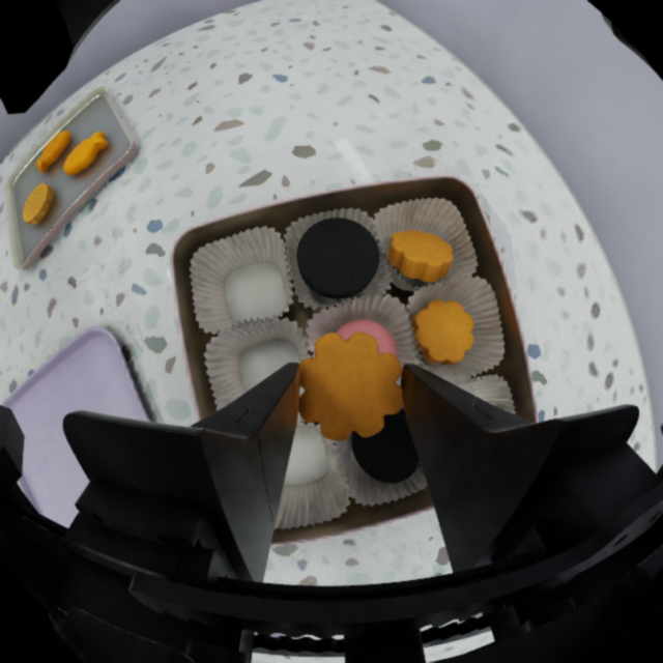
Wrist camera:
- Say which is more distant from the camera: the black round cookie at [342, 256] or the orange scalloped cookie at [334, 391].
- The black round cookie is more distant.
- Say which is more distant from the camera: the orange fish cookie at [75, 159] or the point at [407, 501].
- The orange fish cookie at [75, 159] is more distant.
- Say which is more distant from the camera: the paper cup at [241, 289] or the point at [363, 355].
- The paper cup at [241, 289] is more distant.
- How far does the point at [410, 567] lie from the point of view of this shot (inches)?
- Somewhere near 7.2 in.
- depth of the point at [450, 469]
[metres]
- I'd estimate 0.070 m.
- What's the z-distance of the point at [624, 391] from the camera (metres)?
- Close to 0.200 m.
